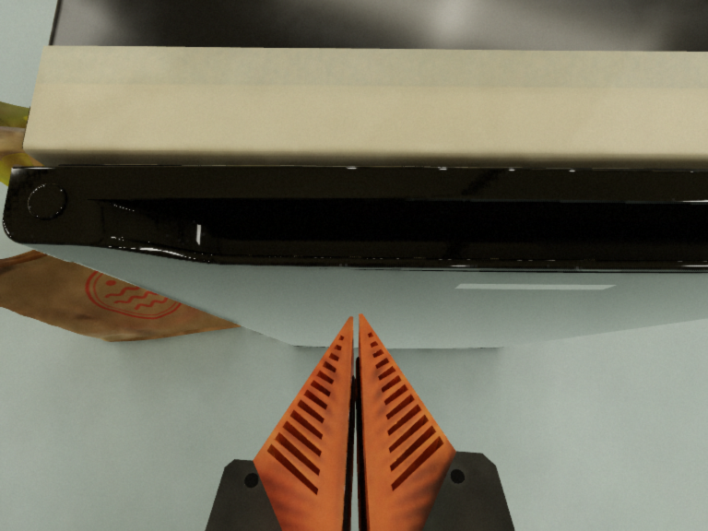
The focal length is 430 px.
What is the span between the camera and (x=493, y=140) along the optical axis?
0.581 feet

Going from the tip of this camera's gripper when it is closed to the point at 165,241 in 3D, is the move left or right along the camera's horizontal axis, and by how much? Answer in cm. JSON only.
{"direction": "left", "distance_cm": 8.1}

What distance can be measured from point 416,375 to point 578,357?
363 mm

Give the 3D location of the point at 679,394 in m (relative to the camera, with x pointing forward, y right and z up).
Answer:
(0.935, 0.708, -0.279)

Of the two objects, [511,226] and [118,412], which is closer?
[511,226]

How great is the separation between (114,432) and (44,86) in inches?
36.60

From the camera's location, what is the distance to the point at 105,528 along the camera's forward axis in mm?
872

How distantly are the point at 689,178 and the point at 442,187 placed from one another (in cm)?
10.0

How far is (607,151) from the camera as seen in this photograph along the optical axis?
0.578ft

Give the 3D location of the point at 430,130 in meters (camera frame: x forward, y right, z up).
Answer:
(0.178, 0.031, 0.056)

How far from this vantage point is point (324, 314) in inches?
14.33

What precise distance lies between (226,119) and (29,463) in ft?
3.497

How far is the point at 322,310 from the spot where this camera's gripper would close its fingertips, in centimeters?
22.4

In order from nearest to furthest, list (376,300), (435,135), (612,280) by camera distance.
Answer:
(435,135) → (612,280) → (376,300)

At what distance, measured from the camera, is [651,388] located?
0.937m

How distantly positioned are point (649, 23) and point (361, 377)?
0.209 meters

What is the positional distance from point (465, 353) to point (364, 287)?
779mm

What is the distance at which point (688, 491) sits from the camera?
2.919 ft

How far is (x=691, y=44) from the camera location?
18.8cm

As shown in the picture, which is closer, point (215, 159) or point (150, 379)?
point (215, 159)

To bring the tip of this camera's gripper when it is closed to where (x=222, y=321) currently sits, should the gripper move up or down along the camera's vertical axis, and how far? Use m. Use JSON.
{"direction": "down", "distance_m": 0.095}

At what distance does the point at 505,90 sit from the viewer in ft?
0.599

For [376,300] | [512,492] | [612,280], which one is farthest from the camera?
[512,492]

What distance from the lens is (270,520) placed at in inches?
2.68

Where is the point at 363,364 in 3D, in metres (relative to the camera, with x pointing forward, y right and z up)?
(0.097, 0.002, -0.022)

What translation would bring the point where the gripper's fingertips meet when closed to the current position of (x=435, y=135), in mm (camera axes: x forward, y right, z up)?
(64, 33, 80)

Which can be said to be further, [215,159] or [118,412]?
[118,412]
